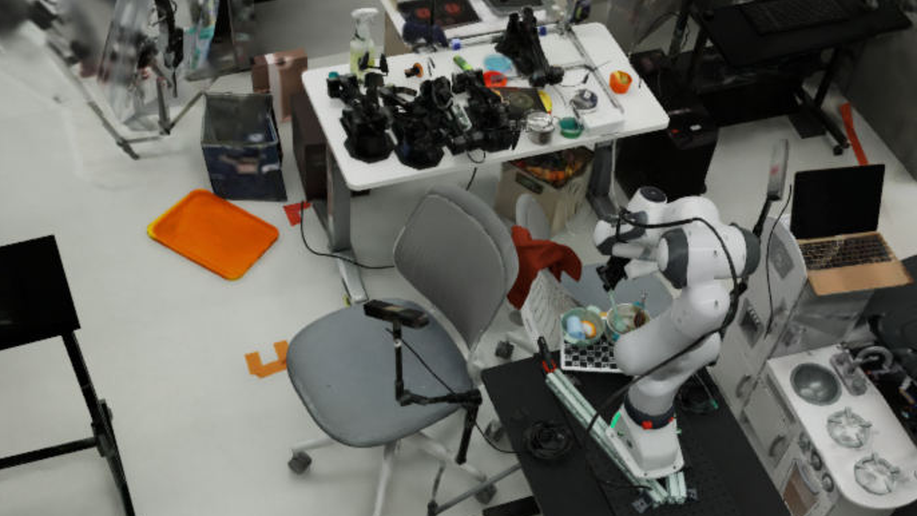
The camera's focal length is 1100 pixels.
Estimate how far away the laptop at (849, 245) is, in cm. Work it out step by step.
True span ≈ 37.0 cm
Edge pixels: (841, 167), (855, 291)
Apparent span = √((855 - 841)² + (291 - 167)²) = 125 px
Distance from the camera = focal length · true span / apparent span = 1100 · 37.0 / 125 = 325.6 cm
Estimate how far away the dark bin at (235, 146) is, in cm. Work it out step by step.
True span ≈ 43.1 cm
Edge pixels: (236, 92), (246, 200)
Apparent span = √((246 - 236)² + (200 - 92)²) = 108 px
Distance from the camera = focal length · true span / apparent span = 1100 · 43.1 / 108 = 439.0 cm
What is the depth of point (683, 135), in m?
4.063
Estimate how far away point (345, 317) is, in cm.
330.3
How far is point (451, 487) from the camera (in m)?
3.631
